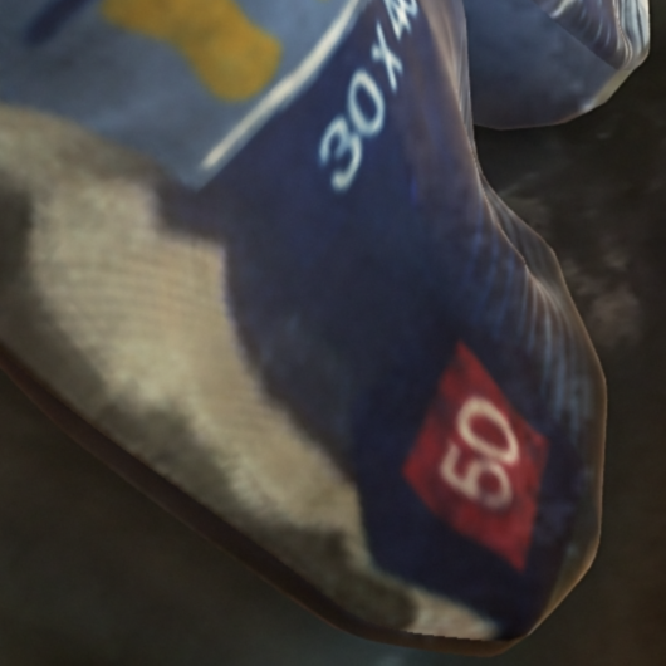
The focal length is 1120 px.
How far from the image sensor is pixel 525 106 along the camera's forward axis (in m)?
0.33

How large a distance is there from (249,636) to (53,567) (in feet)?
0.15

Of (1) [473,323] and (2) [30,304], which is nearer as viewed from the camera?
(2) [30,304]

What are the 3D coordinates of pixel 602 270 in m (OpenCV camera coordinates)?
(0.084, -0.019, 0.347)

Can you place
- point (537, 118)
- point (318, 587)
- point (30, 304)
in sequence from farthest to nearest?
point (537, 118) > point (318, 587) > point (30, 304)

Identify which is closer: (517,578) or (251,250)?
(251,250)

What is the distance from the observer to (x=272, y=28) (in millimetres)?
181

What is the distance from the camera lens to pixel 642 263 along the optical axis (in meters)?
0.35

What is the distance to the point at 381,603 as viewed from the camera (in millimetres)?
193

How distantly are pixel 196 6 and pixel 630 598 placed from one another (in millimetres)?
187

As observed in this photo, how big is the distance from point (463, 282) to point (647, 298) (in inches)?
5.63

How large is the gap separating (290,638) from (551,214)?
0.581 ft

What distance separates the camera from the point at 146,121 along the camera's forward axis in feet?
0.56

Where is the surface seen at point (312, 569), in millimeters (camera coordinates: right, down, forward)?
(-4, 40, 191)

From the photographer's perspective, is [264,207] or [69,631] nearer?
[264,207]

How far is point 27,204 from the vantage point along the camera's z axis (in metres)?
0.17

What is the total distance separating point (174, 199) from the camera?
17.4cm

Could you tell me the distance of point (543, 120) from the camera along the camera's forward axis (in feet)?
1.13

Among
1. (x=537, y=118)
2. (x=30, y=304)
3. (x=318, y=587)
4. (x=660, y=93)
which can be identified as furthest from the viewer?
(x=660, y=93)

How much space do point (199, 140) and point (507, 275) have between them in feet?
0.27

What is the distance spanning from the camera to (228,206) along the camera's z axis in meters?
0.18

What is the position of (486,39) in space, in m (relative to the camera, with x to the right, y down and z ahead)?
(0.040, -0.076, 0.290)
